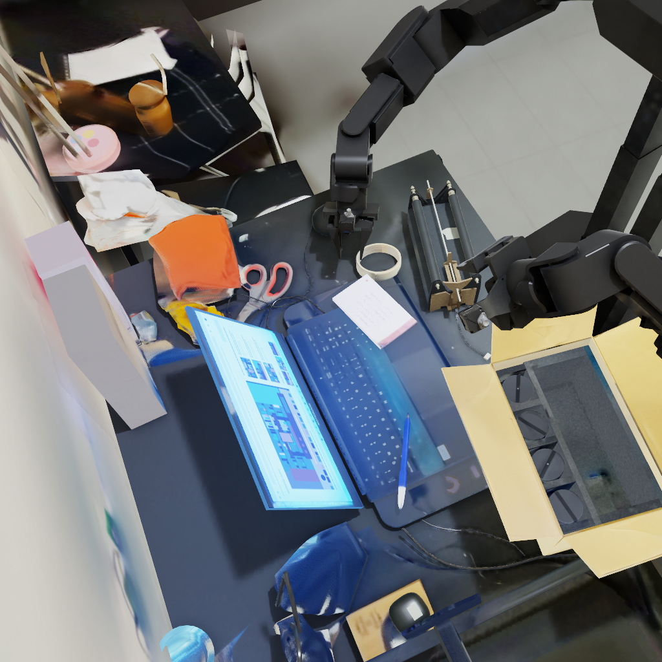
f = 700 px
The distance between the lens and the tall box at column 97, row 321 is 1022 millimetres.
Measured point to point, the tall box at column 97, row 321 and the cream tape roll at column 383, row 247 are 595 millimetres apart.
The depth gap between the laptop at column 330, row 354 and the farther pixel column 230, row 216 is 328 millimetres.
